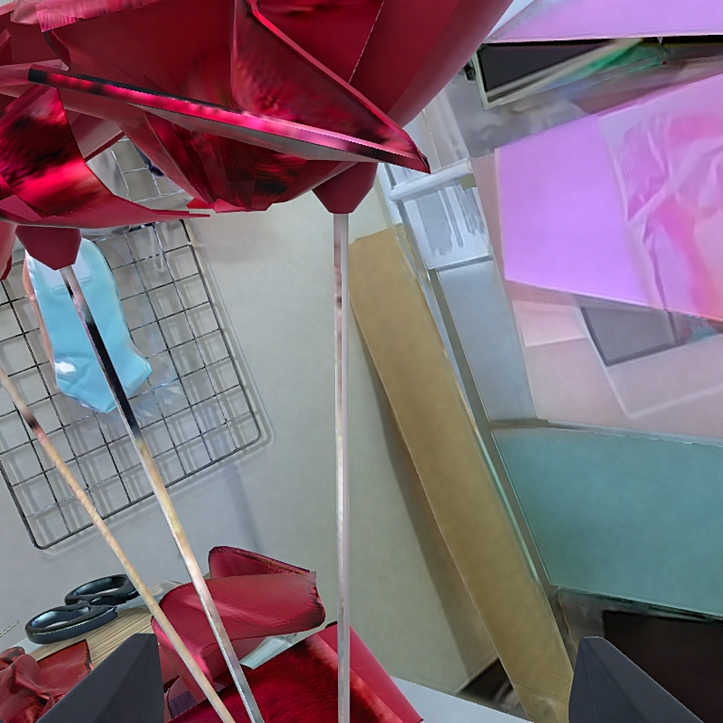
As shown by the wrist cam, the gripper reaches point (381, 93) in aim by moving up.
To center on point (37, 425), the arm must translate left.
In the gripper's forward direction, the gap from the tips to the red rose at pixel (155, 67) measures 2.5 centimetres.
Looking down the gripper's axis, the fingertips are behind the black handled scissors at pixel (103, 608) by 30.4 centimetres.
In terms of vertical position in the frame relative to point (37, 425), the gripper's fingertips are further down.
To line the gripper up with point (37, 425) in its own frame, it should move 8.5 centimetres left and 2.3 centimetres down.
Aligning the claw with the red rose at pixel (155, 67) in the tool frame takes 2.6 centimetres left and 7.3 centimetres up.
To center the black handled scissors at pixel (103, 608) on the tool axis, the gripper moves 15.6 centimetres left and 26.2 centimetres down.
